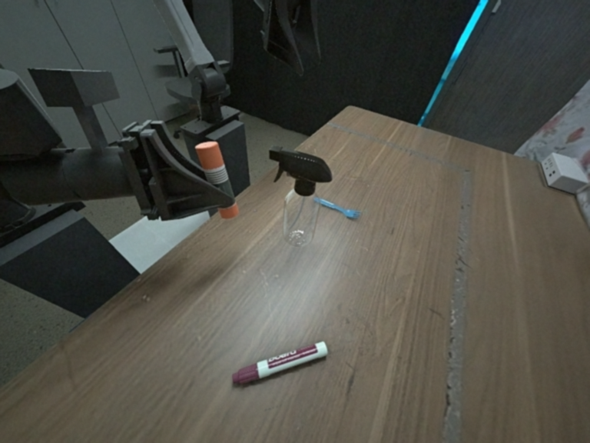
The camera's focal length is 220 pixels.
[request] Looking at this photo, is the white box at pixel (558,179) farther from the camera than the black sprayer at pixel (303,164)? (yes/no)
[reply] Yes
[request] How far back from the lens is the spot at pixel (183,305)?
[reply] Around 325 millimetres
[request] distance camera the glue stick at pixel (213,178)
[reply] Around 274 millimetres
[request] Between the dark red marker at pixel (309,351) and the clear spray bottle at pixel (305,218), which is at greater depth?
[reply] The clear spray bottle
